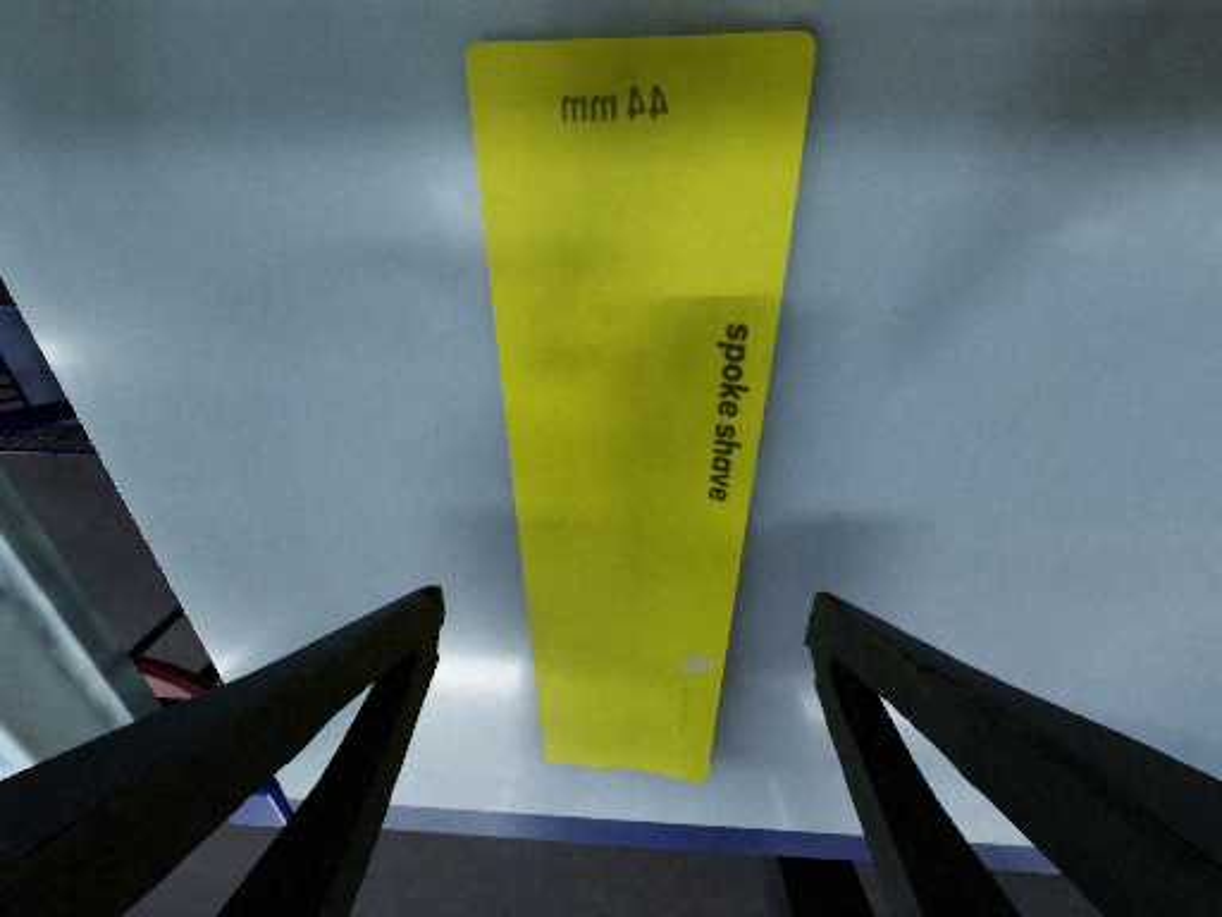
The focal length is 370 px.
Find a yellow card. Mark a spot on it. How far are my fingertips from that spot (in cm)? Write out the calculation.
Where the fingertips would meet: at (620, 612), depth: about 9.2 cm
Yellow card: at (633, 213), depth: about 9.2 cm
Ahead = object depth - fingertip depth = 9.2 - 9.2 = 0.0 cm
Right of the fingertips: about 0.3 cm
Down from the fingertips: about -9.7 cm
Distance = sqrt(ahead^2 + right^2 + down^2) = sqrt(0.0^2 + 0.3^2 + (-9.7)^2) = 9.7 cm
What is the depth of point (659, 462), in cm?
11.6
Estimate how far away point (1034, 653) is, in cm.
14.3
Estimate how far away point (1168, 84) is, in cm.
8.0
